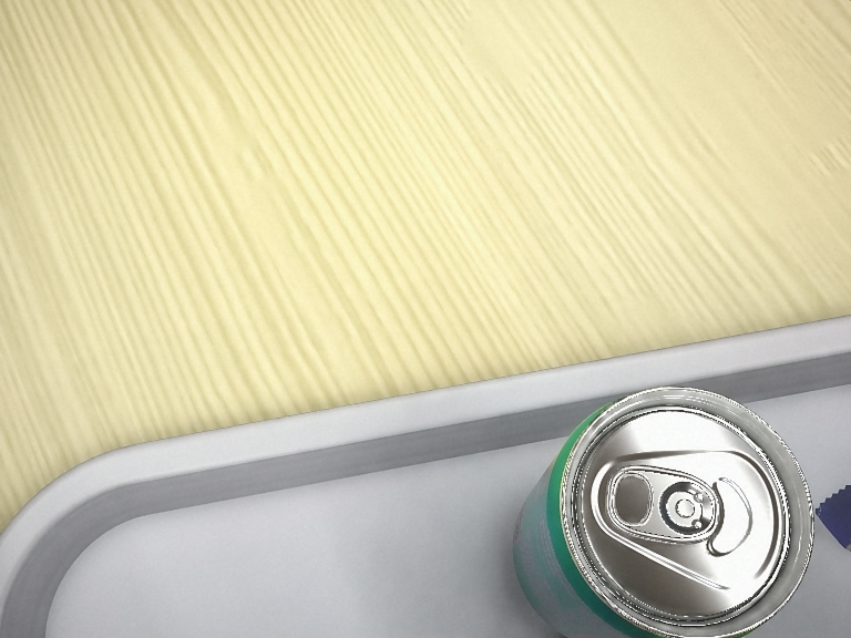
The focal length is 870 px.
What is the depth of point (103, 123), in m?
0.35
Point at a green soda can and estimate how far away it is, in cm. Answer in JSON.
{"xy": [637, 533], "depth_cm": 18.6}
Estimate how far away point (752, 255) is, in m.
0.33
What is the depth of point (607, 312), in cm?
32.0
